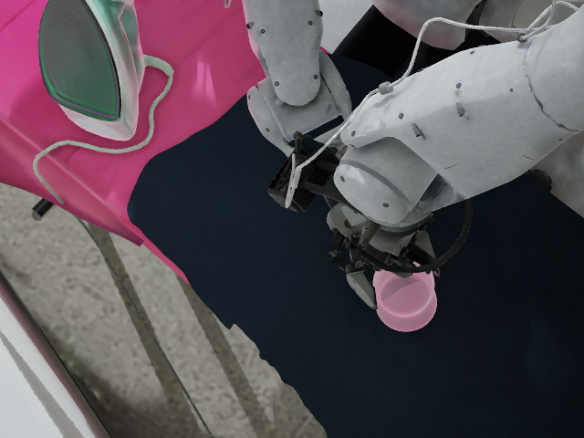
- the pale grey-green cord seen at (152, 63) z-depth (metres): 1.87
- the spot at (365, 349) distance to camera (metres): 1.75
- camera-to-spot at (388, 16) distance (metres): 1.93
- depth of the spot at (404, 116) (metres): 1.28
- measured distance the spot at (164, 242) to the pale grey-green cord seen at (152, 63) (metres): 0.22
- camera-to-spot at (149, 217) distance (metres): 1.83
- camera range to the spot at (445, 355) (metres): 1.74
